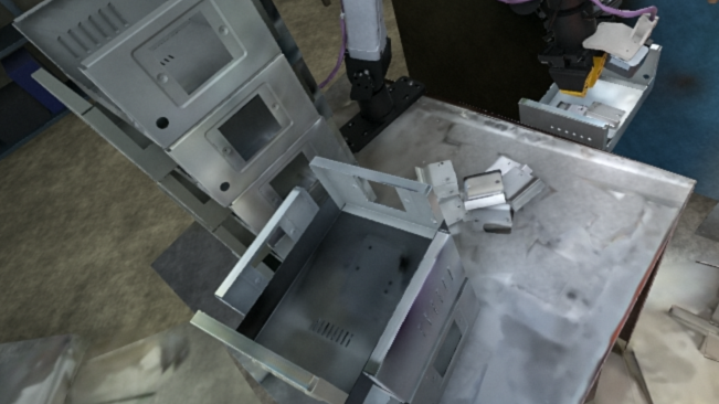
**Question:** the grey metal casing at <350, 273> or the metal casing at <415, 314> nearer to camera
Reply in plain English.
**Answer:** Going with the metal casing.

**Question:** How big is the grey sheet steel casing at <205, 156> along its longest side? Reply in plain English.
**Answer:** It's 0.159 metres long.

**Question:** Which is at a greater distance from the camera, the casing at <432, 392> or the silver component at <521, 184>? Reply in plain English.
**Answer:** The silver component is farther.

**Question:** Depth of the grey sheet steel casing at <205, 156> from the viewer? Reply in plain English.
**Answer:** Approximately 0.440 metres.

